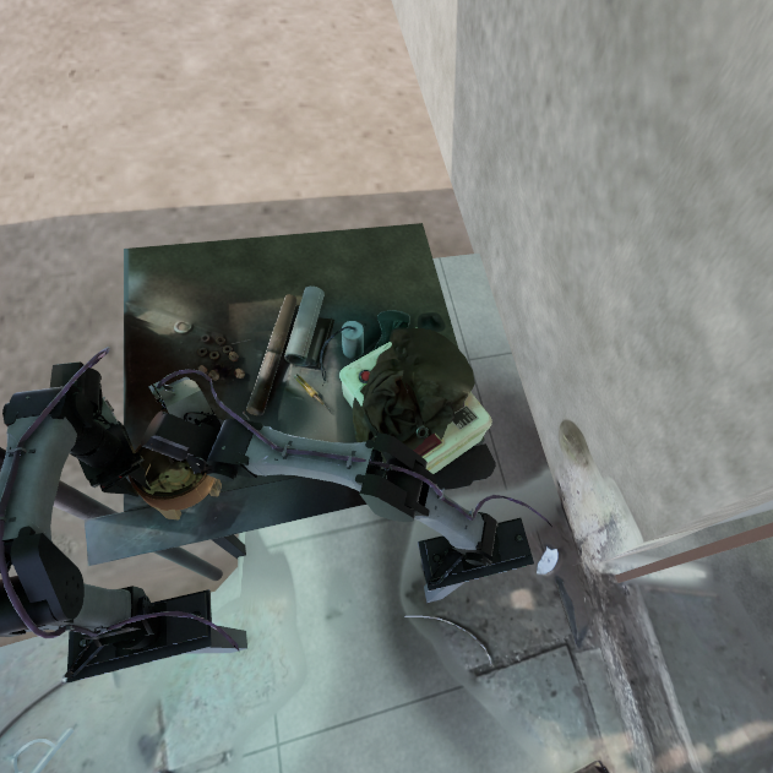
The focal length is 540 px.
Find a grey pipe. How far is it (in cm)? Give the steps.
Pixel: (309, 312)
Edge pixels: (293, 363), (316, 286)
Size in the image = sqrt((316 - 293)**2 + (363 - 286)**2) = 80 px
Physical size ~ 19.5 cm
Depth = focal length * physical size / size in the image = 540 * 19.5 / 80 = 131.6 cm
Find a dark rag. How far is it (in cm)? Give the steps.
Pixel: (417, 348)
Edge pixels: (370, 372), (453, 418)
Size in the image = sqrt((453 - 370)**2 + (418 - 372)**2) = 95 px
Physical size ~ 19.6 cm
Depth = focal length * physical size / size in the image = 540 * 19.6 / 95 = 111.4 cm
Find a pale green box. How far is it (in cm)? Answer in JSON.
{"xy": [471, 415], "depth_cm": 115.3}
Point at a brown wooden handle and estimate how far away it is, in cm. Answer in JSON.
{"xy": [272, 359], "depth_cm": 121.0}
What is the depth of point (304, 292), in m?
1.298
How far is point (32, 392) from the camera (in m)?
0.733
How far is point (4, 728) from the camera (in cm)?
151.5
